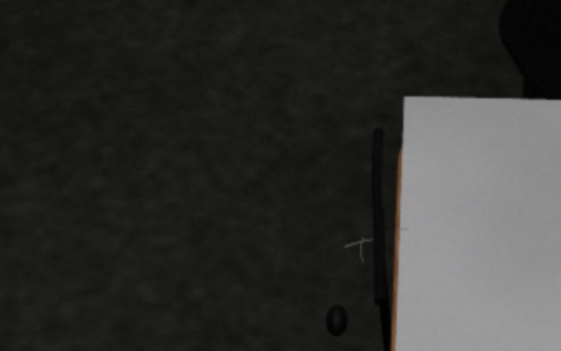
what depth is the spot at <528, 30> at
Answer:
About 1.8 m.
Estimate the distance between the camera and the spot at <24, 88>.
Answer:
About 2.2 m.
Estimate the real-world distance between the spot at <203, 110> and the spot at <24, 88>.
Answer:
About 0.2 m.
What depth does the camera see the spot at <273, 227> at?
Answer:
About 2.0 m.
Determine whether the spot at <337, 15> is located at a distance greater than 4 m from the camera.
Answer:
No.
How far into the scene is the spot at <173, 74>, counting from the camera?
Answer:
About 2.2 m.
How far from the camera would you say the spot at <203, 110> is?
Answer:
About 2.2 m.
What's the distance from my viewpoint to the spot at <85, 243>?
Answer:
About 2.0 m.
